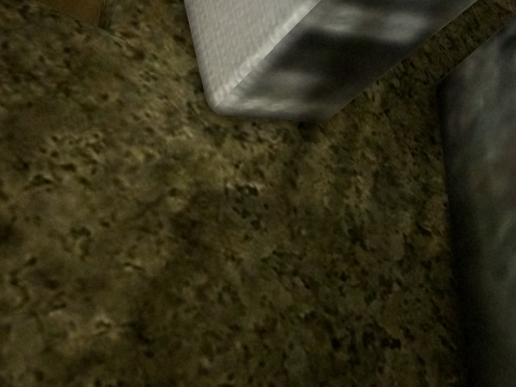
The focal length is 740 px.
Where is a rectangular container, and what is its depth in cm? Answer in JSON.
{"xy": [275, 41], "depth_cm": 31.3}
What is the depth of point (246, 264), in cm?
32.6
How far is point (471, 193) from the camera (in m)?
0.41
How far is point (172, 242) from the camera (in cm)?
31.0
